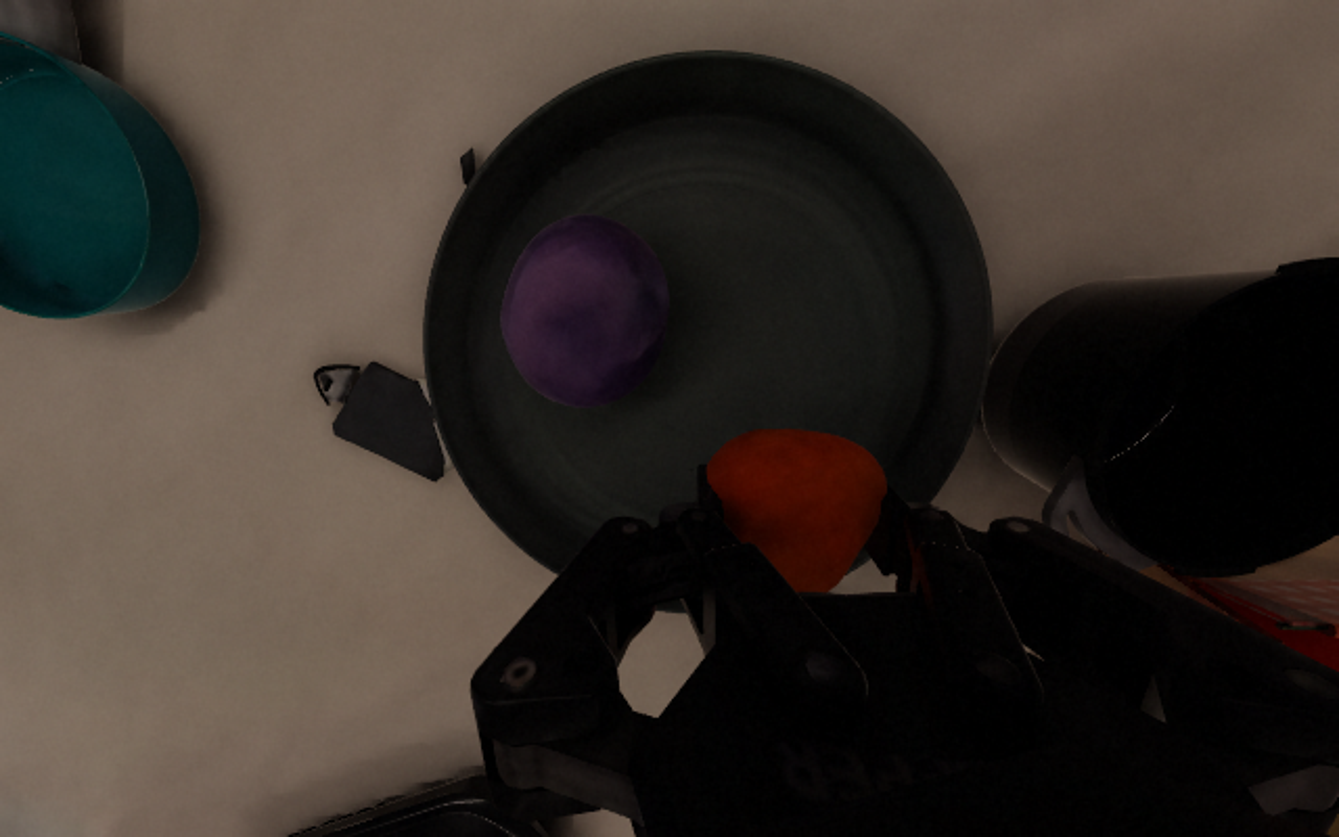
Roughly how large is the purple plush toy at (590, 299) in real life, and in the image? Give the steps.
Real size: about 7.1 cm
Edges: (556, 401), (617, 220)
Apparent size = sqrt((617 - 556)^2 + (401 - 220)^2) = 191 px
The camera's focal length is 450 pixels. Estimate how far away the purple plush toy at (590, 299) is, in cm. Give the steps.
Depth = focal length * real size / apparent size = 450 * 7.1 / 191 = 16.7 cm
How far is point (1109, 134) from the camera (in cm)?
20.3
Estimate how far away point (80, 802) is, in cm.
34.5
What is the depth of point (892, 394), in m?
0.229
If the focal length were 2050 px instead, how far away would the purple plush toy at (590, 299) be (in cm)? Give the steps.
Depth = focal length * real size / apparent size = 2050 * 7.1 / 191 = 76.2 cm
